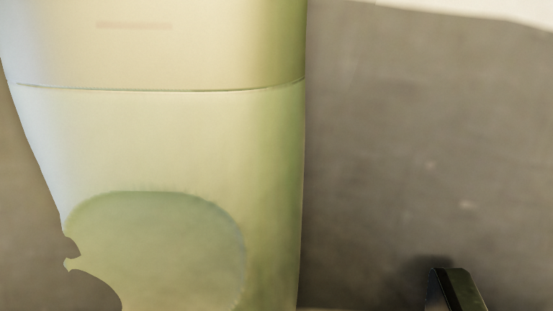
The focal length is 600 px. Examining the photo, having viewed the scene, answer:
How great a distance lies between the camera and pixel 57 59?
8.0 cm

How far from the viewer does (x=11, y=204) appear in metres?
0.088

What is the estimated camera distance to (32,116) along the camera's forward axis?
0.277 feet

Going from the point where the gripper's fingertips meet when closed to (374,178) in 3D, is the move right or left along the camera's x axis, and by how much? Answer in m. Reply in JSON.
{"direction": "right", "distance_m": 0.026}

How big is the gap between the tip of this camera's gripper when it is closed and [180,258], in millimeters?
22

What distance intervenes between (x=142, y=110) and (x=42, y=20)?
17mm

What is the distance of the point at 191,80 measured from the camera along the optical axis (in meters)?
0.081

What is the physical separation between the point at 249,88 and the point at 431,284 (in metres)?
0.048

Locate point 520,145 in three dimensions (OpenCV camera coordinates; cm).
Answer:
(3.8, -0.2, 9.4)

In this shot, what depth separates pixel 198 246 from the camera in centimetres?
9.5

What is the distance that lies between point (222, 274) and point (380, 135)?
3.4 cm

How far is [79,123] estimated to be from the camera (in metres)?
0.084

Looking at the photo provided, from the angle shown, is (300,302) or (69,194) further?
(300,302)

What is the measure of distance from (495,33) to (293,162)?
3.5 centimetres

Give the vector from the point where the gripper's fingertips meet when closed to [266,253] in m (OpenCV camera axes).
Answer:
(0.008, -0.009, -0.019)

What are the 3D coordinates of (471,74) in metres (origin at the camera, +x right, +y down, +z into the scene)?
(0.029, -0.012, 0.089)

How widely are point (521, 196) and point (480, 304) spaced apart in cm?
2.0

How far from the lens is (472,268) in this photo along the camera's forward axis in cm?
10.9

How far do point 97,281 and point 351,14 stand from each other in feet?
0.190

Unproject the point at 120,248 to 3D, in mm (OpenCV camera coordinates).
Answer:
(-25, 15, 95)

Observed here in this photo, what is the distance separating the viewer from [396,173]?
10.1 cm

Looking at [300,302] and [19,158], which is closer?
[19,158]

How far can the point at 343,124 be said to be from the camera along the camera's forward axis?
0.095 metres
